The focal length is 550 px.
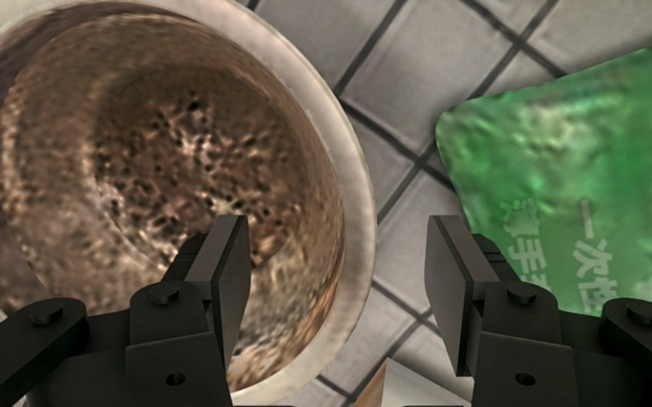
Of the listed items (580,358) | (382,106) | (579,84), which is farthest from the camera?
(382,106)

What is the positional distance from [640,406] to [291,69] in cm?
9.7

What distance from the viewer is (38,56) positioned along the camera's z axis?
161 mm

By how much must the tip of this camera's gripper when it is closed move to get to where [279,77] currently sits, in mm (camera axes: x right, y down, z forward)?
(-14, -43, -7)

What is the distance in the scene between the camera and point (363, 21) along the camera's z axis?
6.85 inches

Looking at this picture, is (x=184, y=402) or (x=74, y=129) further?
(x=74, y=129)

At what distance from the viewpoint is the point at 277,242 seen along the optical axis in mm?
197

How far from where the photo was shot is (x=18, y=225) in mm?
184

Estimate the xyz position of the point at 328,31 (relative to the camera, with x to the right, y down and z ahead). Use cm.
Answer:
(0.1, -5.5, 17.7)

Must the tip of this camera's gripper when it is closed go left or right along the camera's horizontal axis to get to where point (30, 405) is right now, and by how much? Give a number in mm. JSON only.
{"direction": "left", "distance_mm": 52}

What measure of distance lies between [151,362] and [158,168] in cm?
13.2

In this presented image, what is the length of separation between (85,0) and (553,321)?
12.5 centimetres

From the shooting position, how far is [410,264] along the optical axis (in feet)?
0.66

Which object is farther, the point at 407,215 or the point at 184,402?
the point at 407,215

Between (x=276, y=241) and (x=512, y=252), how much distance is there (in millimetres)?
80

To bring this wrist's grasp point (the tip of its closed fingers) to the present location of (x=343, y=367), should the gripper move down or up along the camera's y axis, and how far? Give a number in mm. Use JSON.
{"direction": "down", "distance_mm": 52}

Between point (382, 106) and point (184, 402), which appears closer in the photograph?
point (184, 402)

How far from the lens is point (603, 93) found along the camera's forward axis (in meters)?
0.16

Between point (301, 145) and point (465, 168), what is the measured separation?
53mm

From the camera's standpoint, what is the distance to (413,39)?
0.17 metres

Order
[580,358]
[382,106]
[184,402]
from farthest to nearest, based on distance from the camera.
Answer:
1. [382,106]
2. [580,358]
3. [184,402]

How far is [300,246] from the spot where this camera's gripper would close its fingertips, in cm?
5.2

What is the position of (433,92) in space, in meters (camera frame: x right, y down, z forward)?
(0.035, -0.036, 0.178)

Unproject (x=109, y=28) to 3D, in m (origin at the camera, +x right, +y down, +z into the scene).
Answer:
(-0.063, -0.051, 0.160)

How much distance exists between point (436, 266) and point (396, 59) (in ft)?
0.25

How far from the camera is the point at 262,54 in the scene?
0.13 meters

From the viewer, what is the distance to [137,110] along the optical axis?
0.19m
